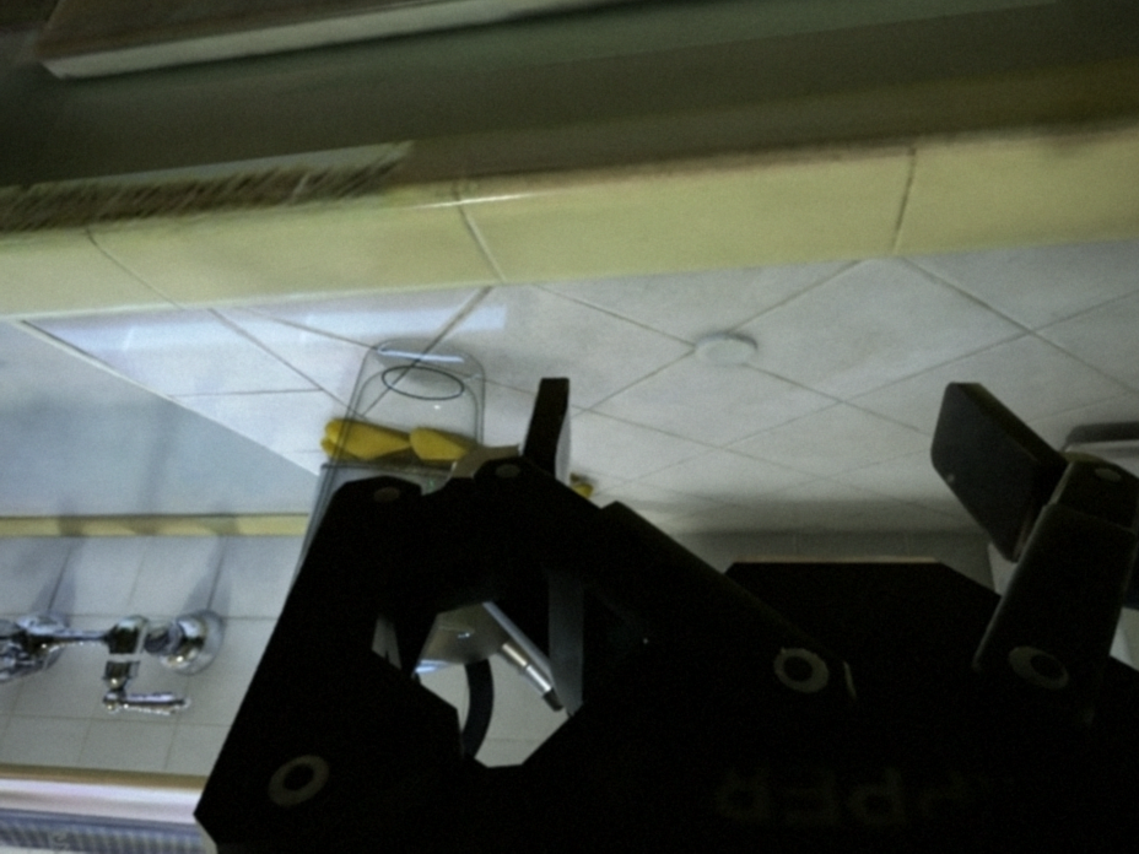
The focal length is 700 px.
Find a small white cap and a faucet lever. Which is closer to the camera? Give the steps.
Small white cap: at (728, 356), depth ≈ 35.2 cm
Faucet lever: at (140, 703), depth ≈ 68.9 cm
Depths: 35.2 < 68.9
Answer: small white cap
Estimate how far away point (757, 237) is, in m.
0.258
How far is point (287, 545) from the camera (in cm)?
82.7
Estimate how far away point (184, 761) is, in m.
0.744
